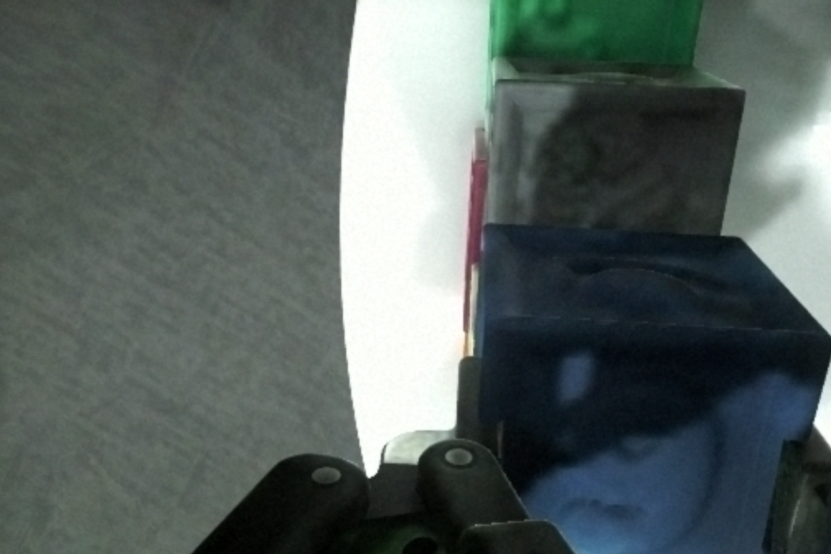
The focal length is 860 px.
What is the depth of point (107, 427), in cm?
122.4
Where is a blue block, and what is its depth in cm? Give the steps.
Pixel: (650, 378)
Endpoints: (478, 407), (811, 429)
Size in the image = √((811 - 478)² + (429 - 407)²) = 334 px
True size ≈ 5.3 cm
Depth = focal length × true size / size in the image = 860 × 5.3 / 334 = 13.6 cm
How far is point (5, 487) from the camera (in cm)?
128.0
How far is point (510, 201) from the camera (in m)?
0.198
